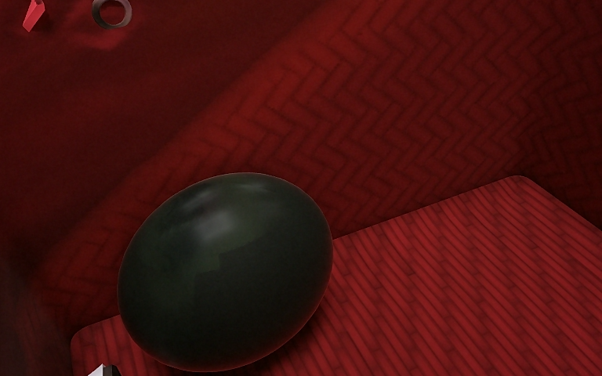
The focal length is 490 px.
**Question:** How far is the dark ovoid @ (233, 269) from me, looking through this camera?
**Answer:** 139 mm.

**Question:** Width of the dark ovoid @ (233, 269) please.
**Answer:** 70 mm.

